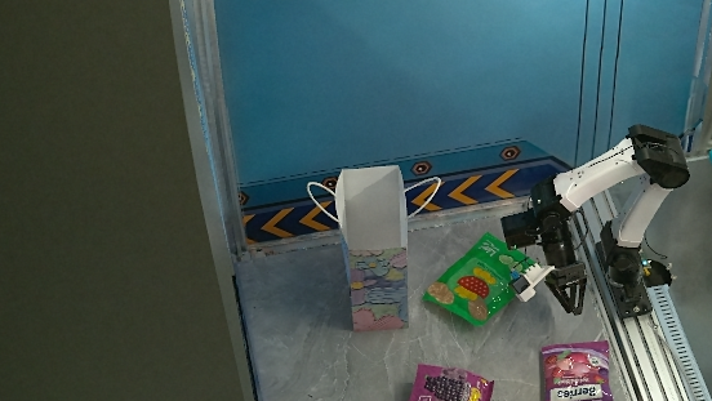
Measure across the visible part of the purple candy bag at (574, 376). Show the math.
Actual span ~ 12.8 cm
Endpoints: (544, 379), (608, 374)
Apparent span = sqrt((608 - 544)**2 + (379 - 374)**2) = 64 px
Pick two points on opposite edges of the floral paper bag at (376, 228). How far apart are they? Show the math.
Actual span ~ 33.5 cm
Endpoints: (372, 167), (385, 329)
Apparent span = sqrt((385 - 372)**2 + (329 - 167)**2) = 163 px
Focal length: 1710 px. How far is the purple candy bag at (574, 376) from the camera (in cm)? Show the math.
Distance from the camera = focal length * actual span / apparent span = 1710 * 12.8 / 64 = 342.0 cm
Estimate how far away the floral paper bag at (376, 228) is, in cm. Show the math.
Distance from the camera = focal length * actual span / apparent span = 1710 * 33.5 / 163 = 351.4 cm
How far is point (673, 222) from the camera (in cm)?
369.0
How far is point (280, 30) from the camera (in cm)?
325.6
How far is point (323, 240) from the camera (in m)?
3.713
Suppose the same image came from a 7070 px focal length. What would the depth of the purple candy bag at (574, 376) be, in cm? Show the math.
Distance from the camera = focal length * actual span / apparent span = 7070 * 12.8 / 64 = 1414.0 cm
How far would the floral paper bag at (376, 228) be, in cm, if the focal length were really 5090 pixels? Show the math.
Distance from the camera = focal length * actual span / apparent span = 5090 * 33.5 / 163 = 1046.1 cm
